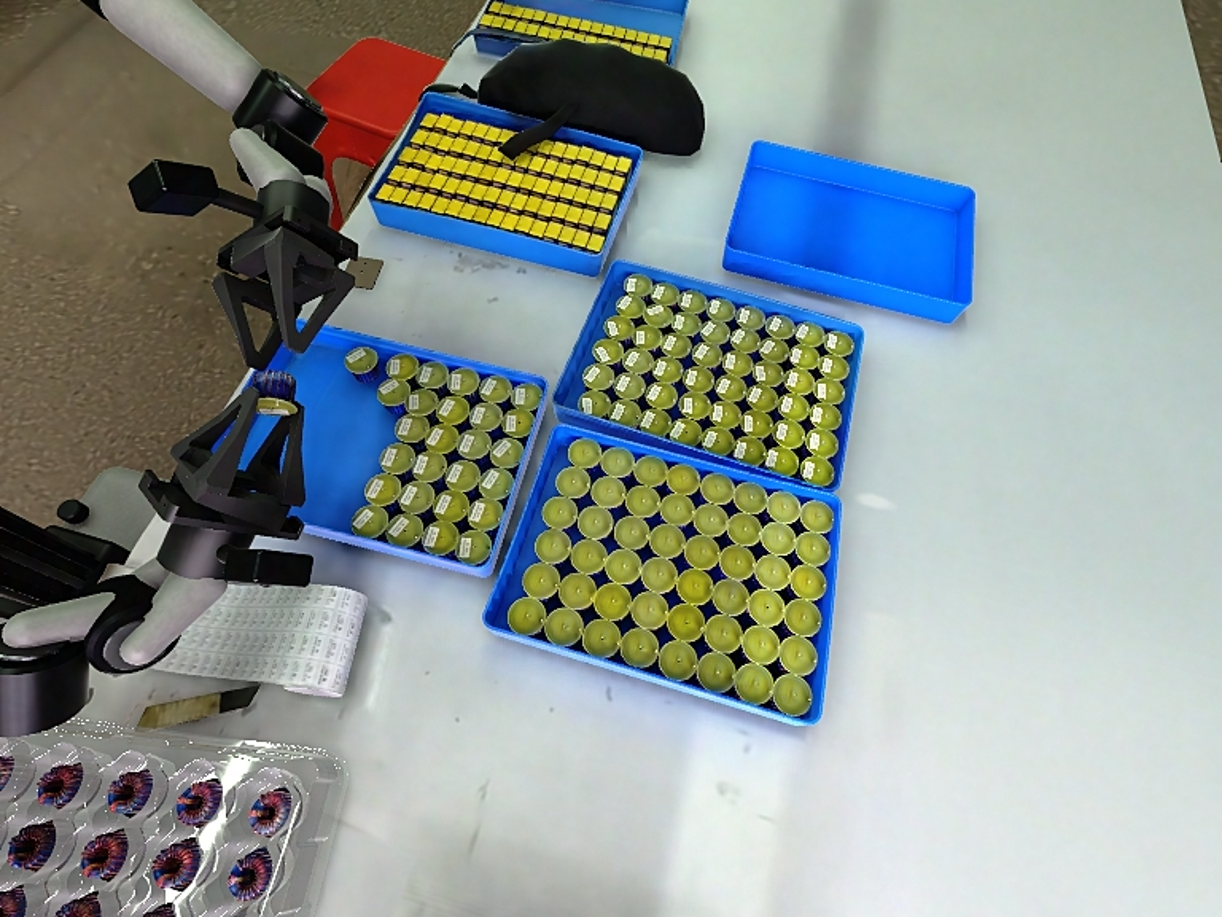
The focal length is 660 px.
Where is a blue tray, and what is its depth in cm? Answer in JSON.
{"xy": [594, 261], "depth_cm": 81.6}
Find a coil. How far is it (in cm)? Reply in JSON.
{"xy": [274, 400], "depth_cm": 49.4}
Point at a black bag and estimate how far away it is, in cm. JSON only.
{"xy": [589, 89], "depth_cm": 89.0}
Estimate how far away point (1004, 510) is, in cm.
71.9
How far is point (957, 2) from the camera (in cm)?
118.3
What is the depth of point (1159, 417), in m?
0.785
